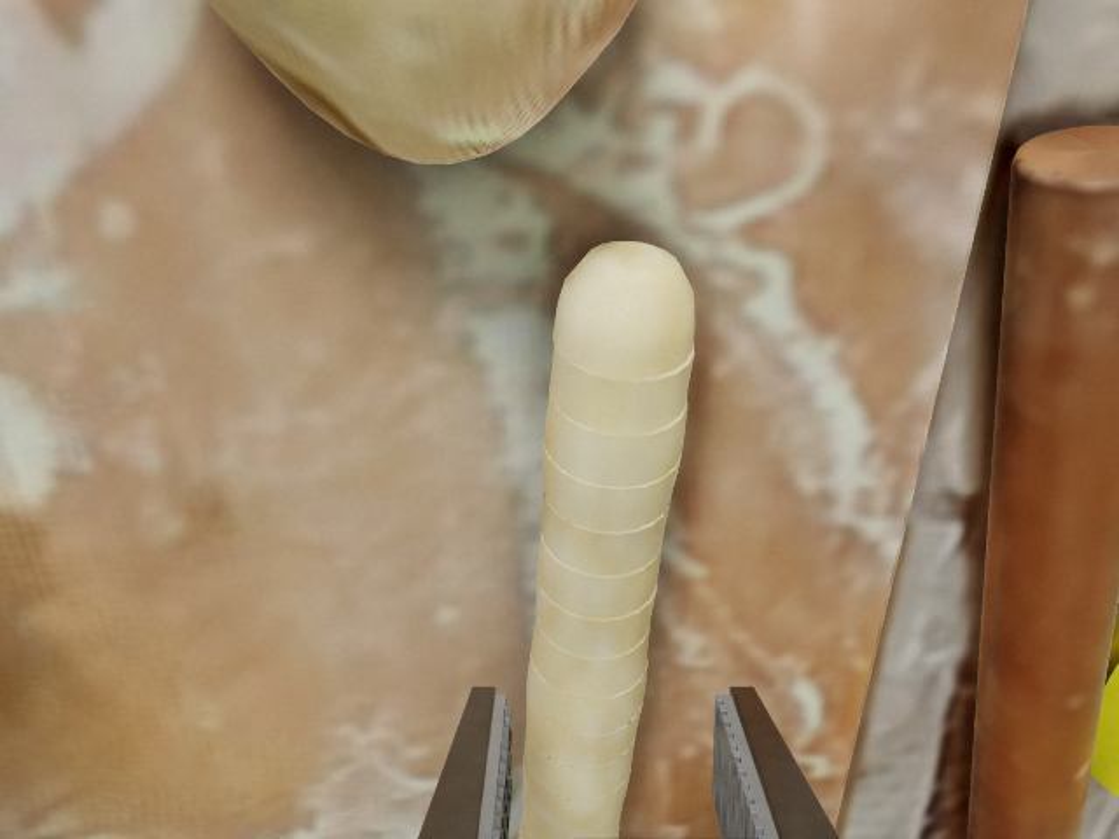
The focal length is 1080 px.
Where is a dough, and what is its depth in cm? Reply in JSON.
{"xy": [579, 789], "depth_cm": 23.8}
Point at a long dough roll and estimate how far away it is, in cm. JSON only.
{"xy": [548, 701], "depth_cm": 22.7}
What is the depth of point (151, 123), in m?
0.17
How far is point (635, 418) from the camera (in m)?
0.19
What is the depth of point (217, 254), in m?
0.19
